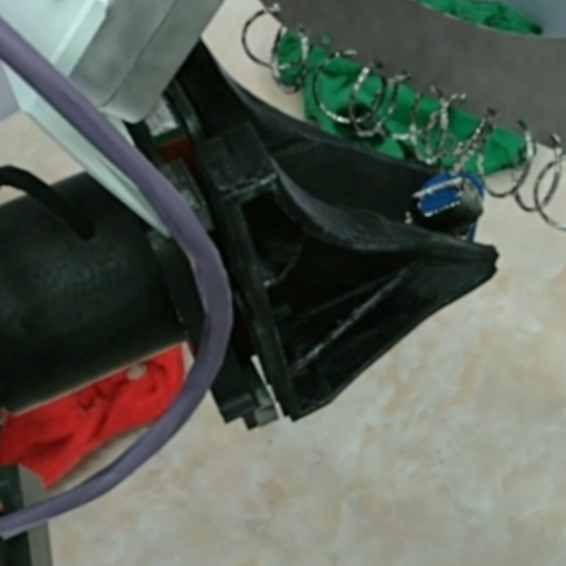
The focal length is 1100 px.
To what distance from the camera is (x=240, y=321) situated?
0.342 m

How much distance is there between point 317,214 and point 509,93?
0.211 feet

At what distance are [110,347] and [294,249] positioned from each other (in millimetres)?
57

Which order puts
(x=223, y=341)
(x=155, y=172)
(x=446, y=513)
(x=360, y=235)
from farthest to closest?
(x=446, y=513) > (x=360, y=235) > (x=223, y=341) > (x=155, y=172)

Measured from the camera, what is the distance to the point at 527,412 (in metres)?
0.710

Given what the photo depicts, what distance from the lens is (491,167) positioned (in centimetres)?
86.3

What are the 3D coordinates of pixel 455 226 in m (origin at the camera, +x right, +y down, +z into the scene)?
(0.056, -0.018, 0.357)

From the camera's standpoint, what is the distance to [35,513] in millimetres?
283

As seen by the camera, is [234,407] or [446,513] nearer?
[234,407]

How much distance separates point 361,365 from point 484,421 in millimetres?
385

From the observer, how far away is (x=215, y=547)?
2.142 ft

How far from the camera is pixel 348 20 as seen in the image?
330 millimetres

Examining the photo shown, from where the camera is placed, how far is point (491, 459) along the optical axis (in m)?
0.686

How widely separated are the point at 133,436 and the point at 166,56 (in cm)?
49.6

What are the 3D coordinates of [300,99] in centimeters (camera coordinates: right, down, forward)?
(1.5, -15.6, 95.2)

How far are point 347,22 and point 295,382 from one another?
109mm

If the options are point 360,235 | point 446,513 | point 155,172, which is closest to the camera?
point 155,172

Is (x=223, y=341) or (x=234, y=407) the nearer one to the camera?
(x=223, y=341)

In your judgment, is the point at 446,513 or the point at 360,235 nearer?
the point at 360,235

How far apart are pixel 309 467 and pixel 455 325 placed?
155 mm

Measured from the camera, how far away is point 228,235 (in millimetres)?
285

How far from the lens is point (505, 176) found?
0.871 meters

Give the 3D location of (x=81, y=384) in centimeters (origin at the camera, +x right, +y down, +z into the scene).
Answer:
(-5.7, 2.9, 31.3)
